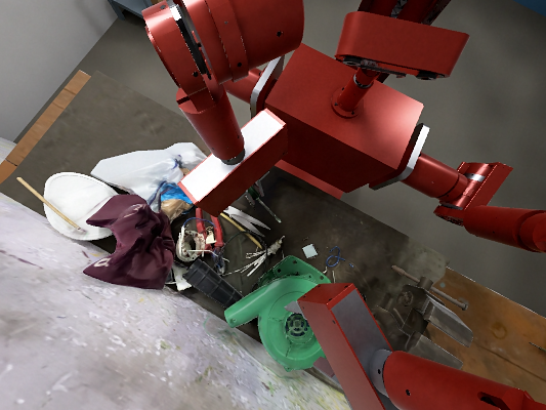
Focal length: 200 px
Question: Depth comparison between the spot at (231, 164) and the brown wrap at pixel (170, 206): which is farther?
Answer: the brown wrap at pixel (170, 206)

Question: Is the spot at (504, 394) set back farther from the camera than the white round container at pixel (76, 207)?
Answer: no

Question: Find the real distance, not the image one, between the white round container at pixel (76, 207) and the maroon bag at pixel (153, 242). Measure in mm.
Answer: 235 mm

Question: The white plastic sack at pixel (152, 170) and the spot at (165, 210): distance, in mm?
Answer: 109 mm

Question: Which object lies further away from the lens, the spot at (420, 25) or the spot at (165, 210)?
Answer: the spot at (165, 210)

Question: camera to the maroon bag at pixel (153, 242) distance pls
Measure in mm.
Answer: 462 mm

